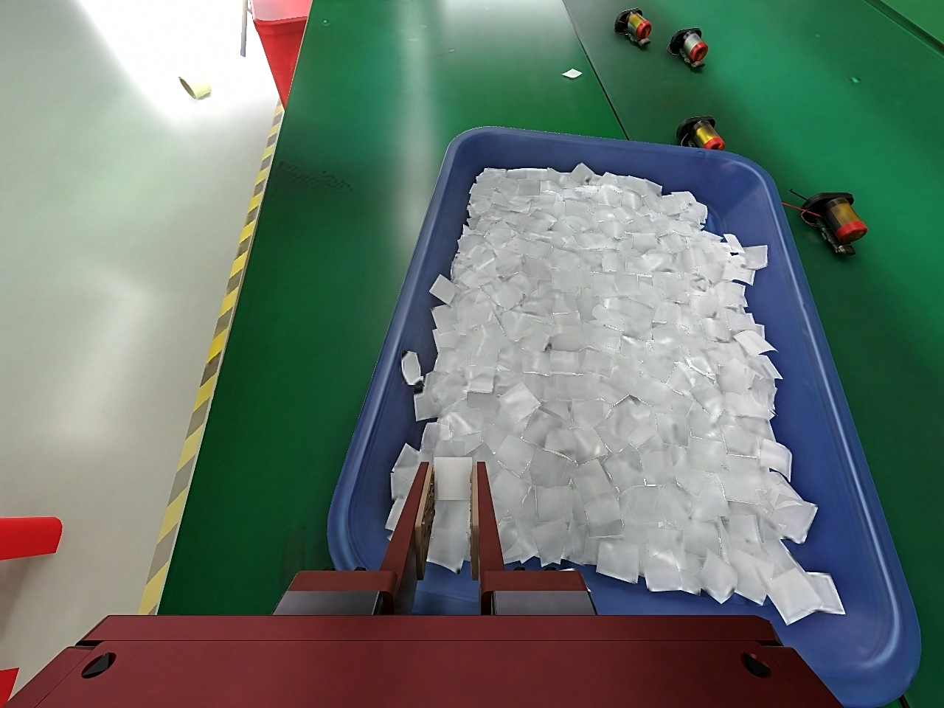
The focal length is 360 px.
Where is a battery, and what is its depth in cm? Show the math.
Location: (846, 226)
Opposite edges: (830, 200), (857, 240)
Size in the image = √((857 − 830)² + (240 − 200)²) = 48 px
Actual size ≈ 3.7 cm
Distance = focal length × actual size / size in the image = 360 × 3.7 / 48 = 27.8 cm
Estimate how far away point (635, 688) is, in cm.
6.4
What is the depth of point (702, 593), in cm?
17.9
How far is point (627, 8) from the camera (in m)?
0.493
